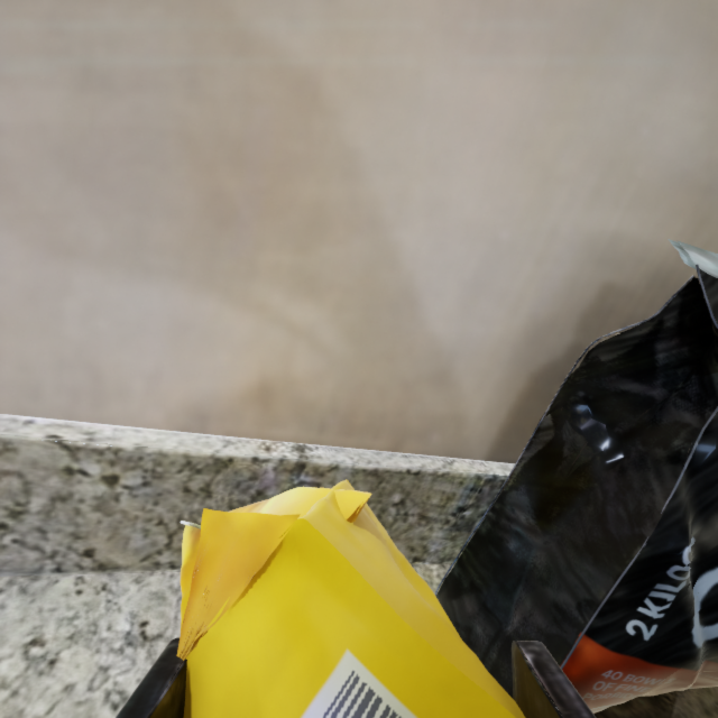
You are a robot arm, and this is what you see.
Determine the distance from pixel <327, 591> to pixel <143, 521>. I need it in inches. About 9 in apart.
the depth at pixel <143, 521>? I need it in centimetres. Maybe 27 cm.
